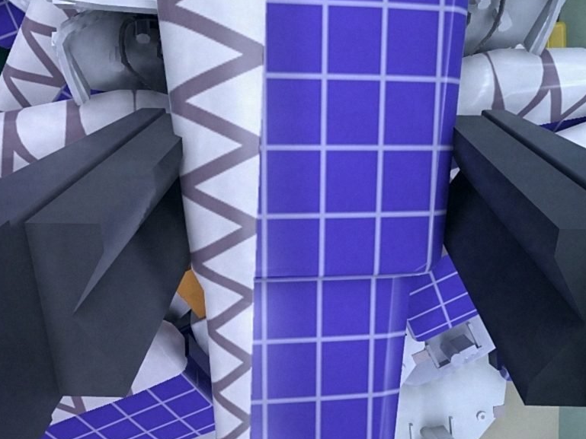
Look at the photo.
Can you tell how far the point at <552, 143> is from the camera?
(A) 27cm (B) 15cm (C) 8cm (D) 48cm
(C) 8cm
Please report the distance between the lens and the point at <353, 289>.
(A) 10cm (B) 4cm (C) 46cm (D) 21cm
(A) 10cm
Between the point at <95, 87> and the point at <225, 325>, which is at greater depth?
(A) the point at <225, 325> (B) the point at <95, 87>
(B) the point at <95, 87>
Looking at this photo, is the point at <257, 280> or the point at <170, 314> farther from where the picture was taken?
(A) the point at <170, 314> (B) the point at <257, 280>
(A) the point at <170, 314>
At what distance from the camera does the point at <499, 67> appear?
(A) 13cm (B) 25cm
(A) 13cm
